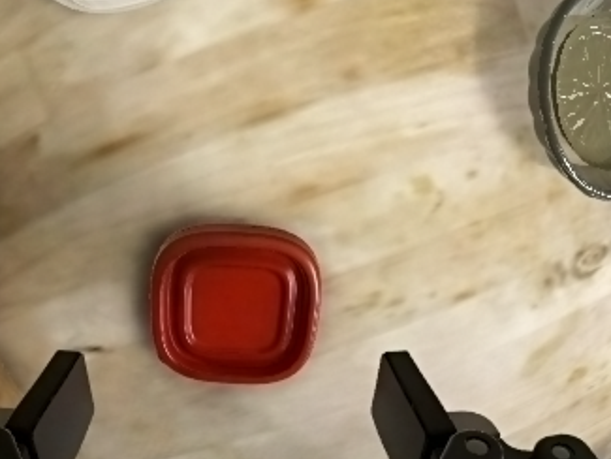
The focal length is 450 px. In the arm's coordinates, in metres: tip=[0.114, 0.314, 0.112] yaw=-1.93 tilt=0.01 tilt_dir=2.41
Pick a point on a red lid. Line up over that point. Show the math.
Red lid: pixel (241, 277)
Where the gripper would land: (235, 295)
Gap right in the image ≈ 0.001 m
Gap up in the image ≈ 0.008 m
Image right, in the arm's axes = (cos(yaw), sin(yaw)) = (cos(-1.93), sin(-1.93)) = (-0.352, -0.936)
Image up, in the arm's axes = (-sin(yaw), cos(yaw)) = (0.936, -0.352)
Move = gap right * image right + gap up * image up = 0.001 * (-0.352, -0.936) + 0.008 * (0.936, -0.352) = (0.007, -0.004) m
Target = tip + move = (0.114, 0.314) + (0.007, -0.004) = (0.121, 0.310) m
Length of the move = sqrt(0.007^2 + (-0.004)^2) = 0.008 m
Lined up already (within 0.02 m)? 0.008 < 0.02, so yes
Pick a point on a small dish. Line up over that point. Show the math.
Small dish: pixel (610, 61)
Where the gripper would land: (235, 295)
Gap right in the image ≈ 0.164 m
Gap up in the image ≈ 0.111 m
Image right, in the arm's axes = (cos(yaw), sin(yaw)) = (cos(-1.93), sin(-1.93)) = (-0.352, -0.936)
Image up, in the arm's axes = (-sin(yaw), cos(yaw)) = (0.936, -0.352)
Move = gap right * image right + gap up * image up = 0.164 * (-0.352, -0.936) + 0.111 * (0.936, -0.352) = (0.046, -0.193) m
Target = tip + move = (0.114, 0.314) + (0.046, -0.193) = (0.160, 0.121) m
Length of the move = sqrt(0.046^2 + (-0.193)^2) = 0.198 m
Lined up already (within 0.02 m)? 0.198 >= 0.02, so no
